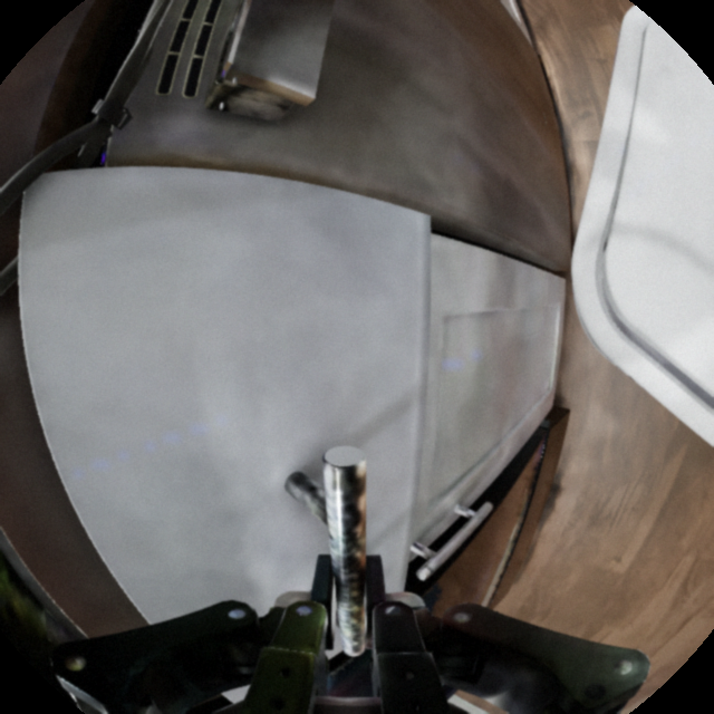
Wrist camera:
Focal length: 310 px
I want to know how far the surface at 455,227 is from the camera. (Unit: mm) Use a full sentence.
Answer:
The distance between the camera and the surface at 455,227 comes out to 237 mm.
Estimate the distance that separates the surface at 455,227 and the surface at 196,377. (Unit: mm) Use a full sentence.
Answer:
The segment joining the surface at 455,227 and the surface at 196,377 has a length of 234 mm.
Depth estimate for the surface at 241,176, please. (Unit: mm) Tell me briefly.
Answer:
The surface at 241,176 sits 76 mm from the camera.
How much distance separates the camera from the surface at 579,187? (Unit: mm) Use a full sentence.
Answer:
The estimated depth of the surface at 579,187 from the camera is 551 mm.
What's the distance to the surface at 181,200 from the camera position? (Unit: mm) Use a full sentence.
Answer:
Relative to the camera, the surface at 181,200 sits at a depth of 66 mm.
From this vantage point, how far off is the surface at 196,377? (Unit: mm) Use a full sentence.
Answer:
The surface at 196,377 lies at roughly 79 mm from the camera.
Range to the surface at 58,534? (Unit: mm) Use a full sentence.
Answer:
The distance from the camera to the surface at 58,534 is 60 mm.
